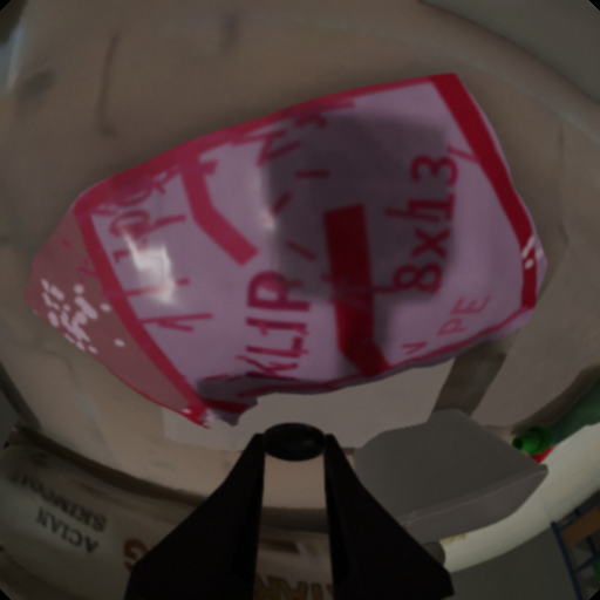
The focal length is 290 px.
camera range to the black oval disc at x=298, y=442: 10.5 centimeters
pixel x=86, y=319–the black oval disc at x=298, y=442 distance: 9.4 centimeters
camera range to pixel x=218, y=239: 7.0 centimeters
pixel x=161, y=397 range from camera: 10.4 centimeters
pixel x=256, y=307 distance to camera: 7.7 centimeters
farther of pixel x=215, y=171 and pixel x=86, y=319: Pixel x=86, y=319
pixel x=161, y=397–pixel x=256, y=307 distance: 6.5 centimeters
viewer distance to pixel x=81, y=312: 8.3 centimeters
